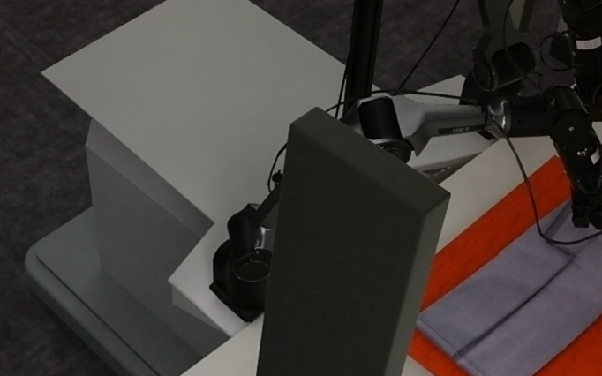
- How far from the camera would you say the spot at pixel (171,10) is in m?
- 2.41 m
- Pick the farther one: the spot at pixel (355,269) or the spot at pixel (222,109).
- the spot at pixel (222,109)
- Depth estimate for the spot at pixel (332,373), please. In m, please.
- 1.07 m
- How far back from the lens is the spot at pixel (486,176) in m?
- 2.13 m
